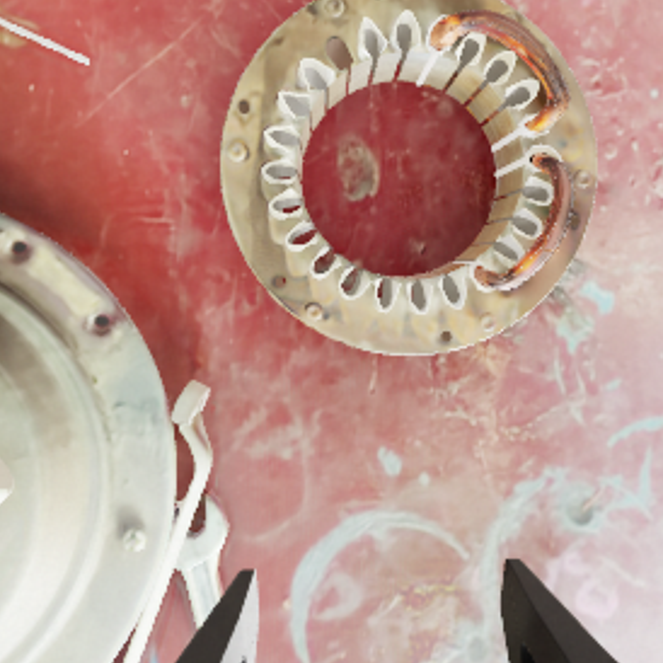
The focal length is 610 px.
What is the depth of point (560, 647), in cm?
9.4
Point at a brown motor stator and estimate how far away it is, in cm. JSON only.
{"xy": [378, 25], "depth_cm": 23.1}
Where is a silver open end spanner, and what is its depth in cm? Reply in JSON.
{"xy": [199, 545], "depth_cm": 25.4}
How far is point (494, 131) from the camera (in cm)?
25.8
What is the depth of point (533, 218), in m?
0.233
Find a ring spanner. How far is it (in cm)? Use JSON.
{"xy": [182, 414], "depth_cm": 23.9}
